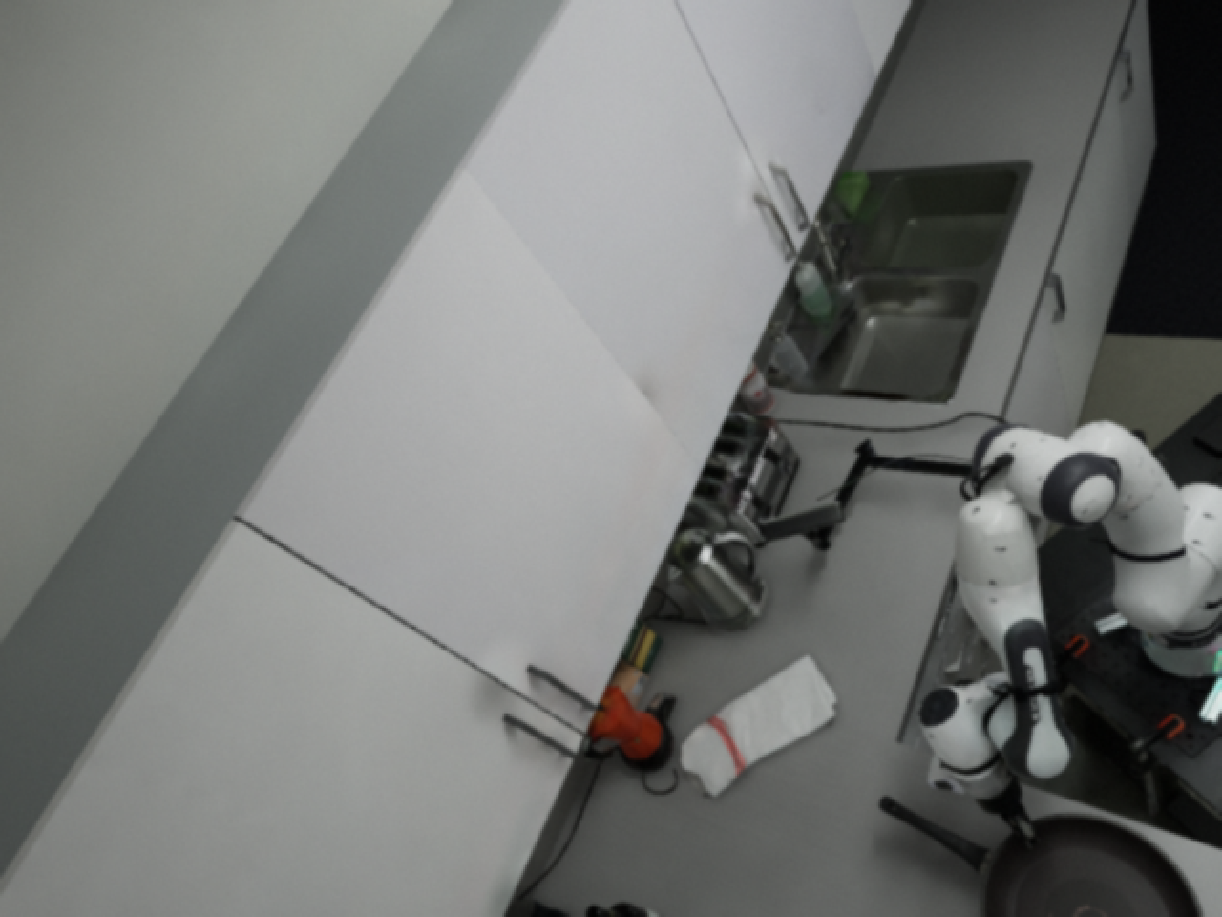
i wonder if the white towel at (737, 730) is wider than 0.2 ft
Reply YES or NO.
=> YES
Between the cabinet door at (464, 346) and the orange moka pot at (611, 709), what's the distance? (in feet) Answer in a sentence.
=> The cabinet door at (464, 346) and the orange moka pot at (611, 709) are 3.1 ft apart.
The electric kettle at (720, 602): how wide? (in feet) Answer in a sentence.
=> The real-world width of the electric kettle at (720, 602) is close to 0.6 ft.
Need the farther of the electric kettle at (720, 602) and the cabinet door at (464, 346) from the camera. Answer in a sentence.
=> In terms of distance to the camera, between the electric kettle at (720, 602) and the cabinet door at (464, 346) the larger belongs to the electric kettle.
What depth does the camera see the white towel at (737, 730) at? (in feet) Answer in a sentence.
=> In camera coordinates, the white towel at (737, 730) has a depth of 6.4 ft.
